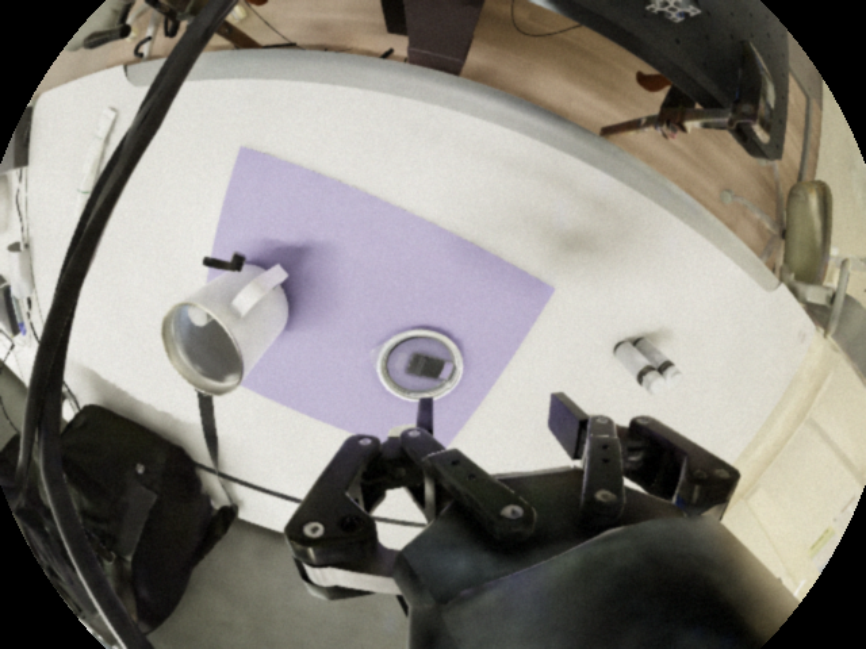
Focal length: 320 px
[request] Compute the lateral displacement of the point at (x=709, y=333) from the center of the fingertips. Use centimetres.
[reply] My estimate is 35.2 cm right.
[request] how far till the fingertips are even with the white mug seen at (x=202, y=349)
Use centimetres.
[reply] 7.8 cm in the pointing direction.
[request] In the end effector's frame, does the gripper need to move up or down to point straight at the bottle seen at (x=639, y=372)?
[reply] It's down in the gripper's frame.
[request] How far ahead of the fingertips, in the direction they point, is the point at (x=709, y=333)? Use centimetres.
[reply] Something like 15.6 cm.
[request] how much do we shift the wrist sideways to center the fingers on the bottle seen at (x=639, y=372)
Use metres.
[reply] About 0.177 m right.
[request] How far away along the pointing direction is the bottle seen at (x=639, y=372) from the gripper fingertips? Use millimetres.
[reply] The bottle seen at (x=639, y=372): 101 mm.
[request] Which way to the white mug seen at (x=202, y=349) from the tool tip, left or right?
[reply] Left!
